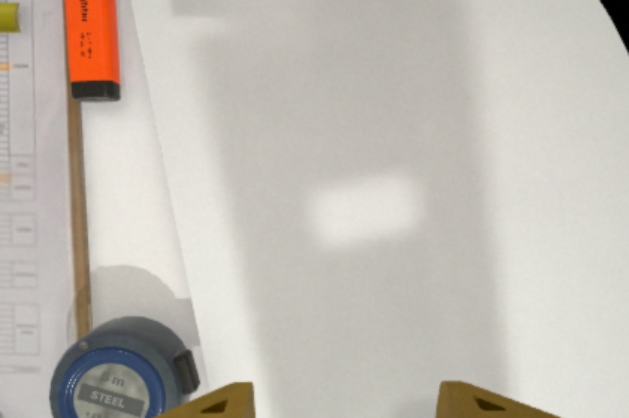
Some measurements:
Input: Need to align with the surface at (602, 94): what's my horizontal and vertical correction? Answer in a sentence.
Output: To center the surface at (602, 94) on the tool axis, the gripper moves 14.8 cm to the right and 2.9 cm up.
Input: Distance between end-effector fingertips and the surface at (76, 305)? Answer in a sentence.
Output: From the end effector fingertips to the surface at (76, 305) it is 22.6 cm.
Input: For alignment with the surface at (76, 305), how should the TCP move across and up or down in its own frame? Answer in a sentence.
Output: Aligning the claw with the surface at (76, 305) in the gripper frame takes 14.7 cm to the left and 9.1 cm down.
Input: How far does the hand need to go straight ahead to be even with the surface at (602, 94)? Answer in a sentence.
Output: The axial distance from the jaws to the surface at (602, 94) is 17.2 cm.
